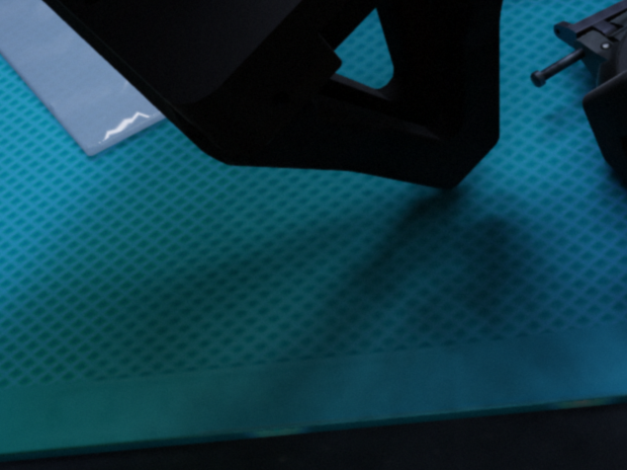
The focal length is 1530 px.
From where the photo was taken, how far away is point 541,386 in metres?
0.26

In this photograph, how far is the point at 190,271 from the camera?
301 mm

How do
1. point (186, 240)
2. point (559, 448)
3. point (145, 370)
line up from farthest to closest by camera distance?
point (186, 240), point (145, 370), point (559, 448)

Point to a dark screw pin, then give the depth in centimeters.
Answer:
(538, 82), 30.4 centimeters

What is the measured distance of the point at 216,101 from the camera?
187mm

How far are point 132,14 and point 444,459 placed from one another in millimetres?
102

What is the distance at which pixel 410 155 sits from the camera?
0.895 ft

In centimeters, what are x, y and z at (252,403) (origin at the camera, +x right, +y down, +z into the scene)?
(-1.1, 3.0, 27.5)

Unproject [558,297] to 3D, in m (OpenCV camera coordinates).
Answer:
(0.044, 0.011, 0.277)

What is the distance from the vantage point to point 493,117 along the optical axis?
28.4 centimetres

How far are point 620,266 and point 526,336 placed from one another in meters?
0.02

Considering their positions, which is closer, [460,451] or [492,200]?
[460,451]

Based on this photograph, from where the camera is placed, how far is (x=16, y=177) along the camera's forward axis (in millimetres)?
332

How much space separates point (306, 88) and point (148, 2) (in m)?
0.02

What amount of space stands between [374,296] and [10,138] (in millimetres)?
102

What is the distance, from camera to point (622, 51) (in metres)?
0.30

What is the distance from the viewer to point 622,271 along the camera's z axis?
27.8cm

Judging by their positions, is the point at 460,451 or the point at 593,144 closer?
the point at 460,451
